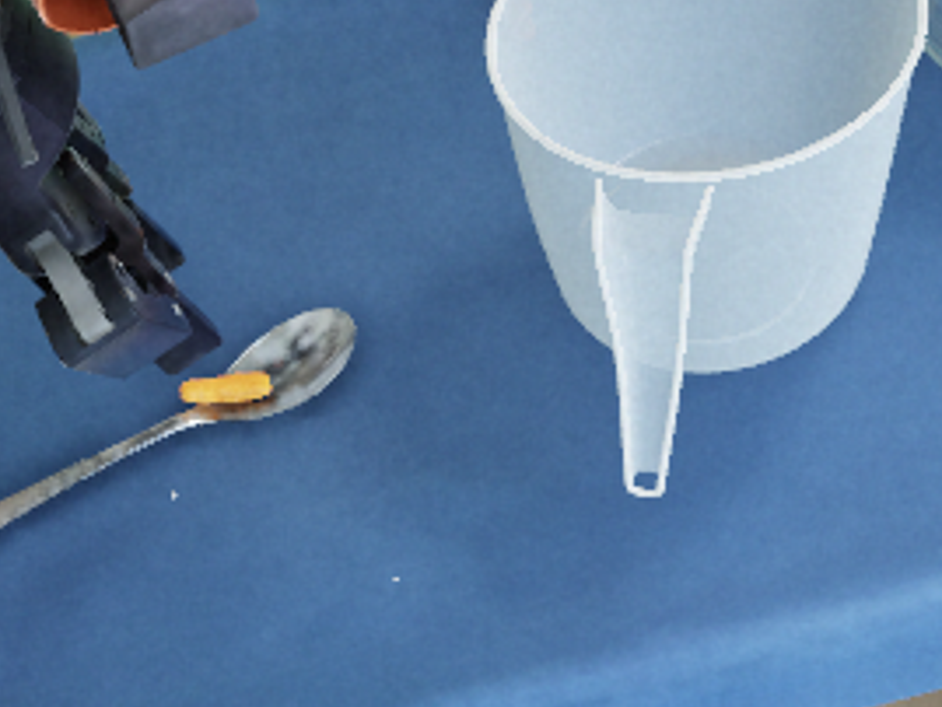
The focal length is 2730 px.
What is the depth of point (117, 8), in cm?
70.5
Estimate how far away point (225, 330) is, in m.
0.97
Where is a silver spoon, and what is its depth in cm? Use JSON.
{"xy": [299, 355], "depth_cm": 95.4}
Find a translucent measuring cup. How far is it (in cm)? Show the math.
Location: (744, 176)
Edges: (535, 225), (906, 94)
Size in the image = √((906 − 535)² + (225 − 94)²) = 393 px
Actual size ≈ 12.3 cm
Depth = focal length × actual size / size in the image = 2730 × 12.3 / 393 = 85.4 cm
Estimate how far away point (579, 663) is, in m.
0.88
